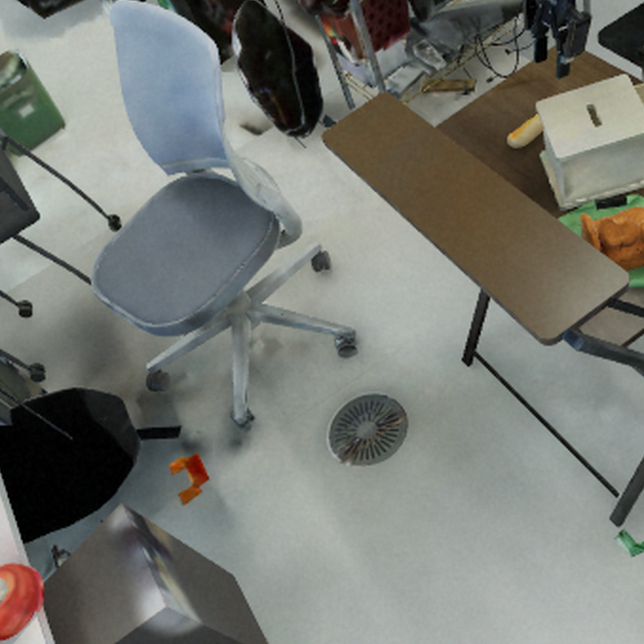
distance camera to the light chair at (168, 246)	188 cm
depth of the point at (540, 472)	161 cm
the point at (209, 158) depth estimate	197 cm
